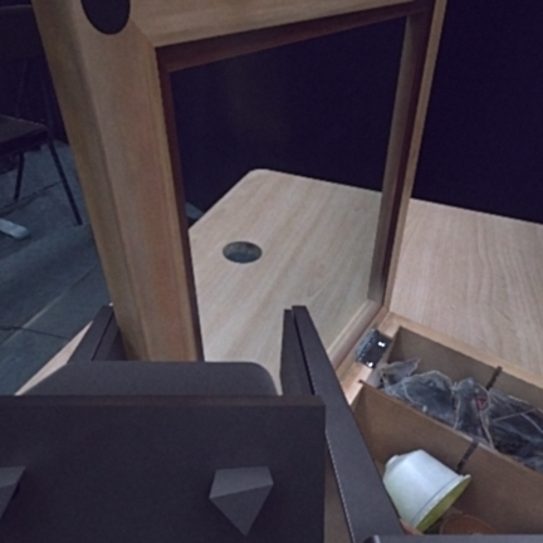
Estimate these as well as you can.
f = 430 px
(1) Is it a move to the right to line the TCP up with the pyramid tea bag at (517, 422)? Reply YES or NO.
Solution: YES
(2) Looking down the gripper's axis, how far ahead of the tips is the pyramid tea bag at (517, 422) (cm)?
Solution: roughly 8.7 centimeters
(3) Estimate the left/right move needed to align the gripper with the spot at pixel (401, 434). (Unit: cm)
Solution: right by 12.0 centimeters
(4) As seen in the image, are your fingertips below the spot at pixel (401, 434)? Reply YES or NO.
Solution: NO
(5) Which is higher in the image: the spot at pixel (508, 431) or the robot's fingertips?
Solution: the robot's fingertips
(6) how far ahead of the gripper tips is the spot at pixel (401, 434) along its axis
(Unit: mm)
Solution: roughly 96 millimeters
